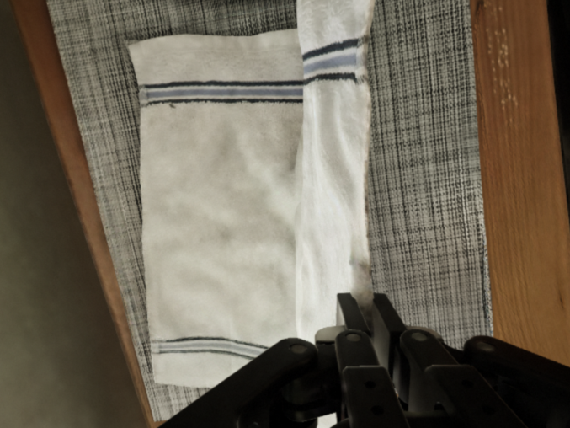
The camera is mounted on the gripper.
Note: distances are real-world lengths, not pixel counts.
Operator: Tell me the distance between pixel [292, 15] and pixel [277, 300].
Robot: 23.6cm
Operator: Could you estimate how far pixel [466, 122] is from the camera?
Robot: 30.5cm
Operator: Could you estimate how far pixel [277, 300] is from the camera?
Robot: 33.6cm
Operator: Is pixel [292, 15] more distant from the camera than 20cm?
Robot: yes
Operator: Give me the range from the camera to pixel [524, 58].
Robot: 29.6cm
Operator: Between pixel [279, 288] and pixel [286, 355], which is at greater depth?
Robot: pixel [279, 288]
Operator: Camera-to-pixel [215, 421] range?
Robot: 8.5cm
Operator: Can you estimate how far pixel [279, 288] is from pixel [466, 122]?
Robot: 20.8cm
